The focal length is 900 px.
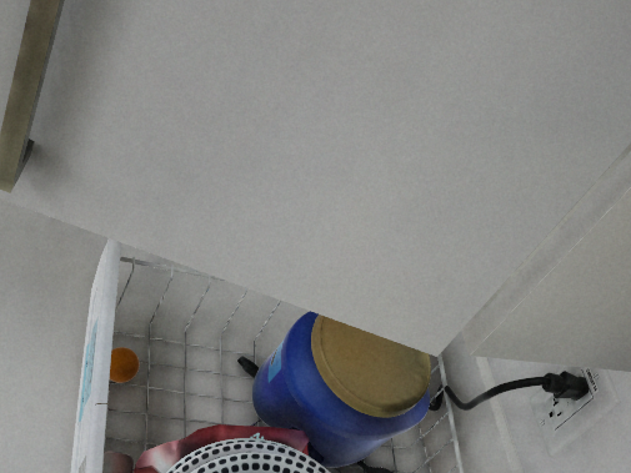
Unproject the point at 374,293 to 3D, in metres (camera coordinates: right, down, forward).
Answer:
(0.037, 0.036, 0.562)

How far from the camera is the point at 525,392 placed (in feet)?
3.334

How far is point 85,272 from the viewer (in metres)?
1.117

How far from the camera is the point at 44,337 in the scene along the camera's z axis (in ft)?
3.397

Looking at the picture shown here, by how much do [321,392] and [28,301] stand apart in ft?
1.189

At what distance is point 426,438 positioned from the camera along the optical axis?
1157mm

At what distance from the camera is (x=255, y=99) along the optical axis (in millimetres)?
467

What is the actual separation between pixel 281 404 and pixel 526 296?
527 millimetres

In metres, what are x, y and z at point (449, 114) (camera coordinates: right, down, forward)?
(0.069, -0.063, 0.460)

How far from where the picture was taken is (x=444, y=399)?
1133 millimetres

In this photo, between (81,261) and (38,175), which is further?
(81,261)

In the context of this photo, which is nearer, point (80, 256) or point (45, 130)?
point (45, 130)

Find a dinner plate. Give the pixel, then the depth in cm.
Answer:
[218, 453], 92.2 cm

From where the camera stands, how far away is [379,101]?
0.459 m

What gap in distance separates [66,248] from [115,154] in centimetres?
65.8

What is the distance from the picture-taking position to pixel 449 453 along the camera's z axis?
1.107m

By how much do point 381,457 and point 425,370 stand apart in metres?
0.161

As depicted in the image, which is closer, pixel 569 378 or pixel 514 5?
pixel 514 5

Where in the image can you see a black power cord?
(516, 383)
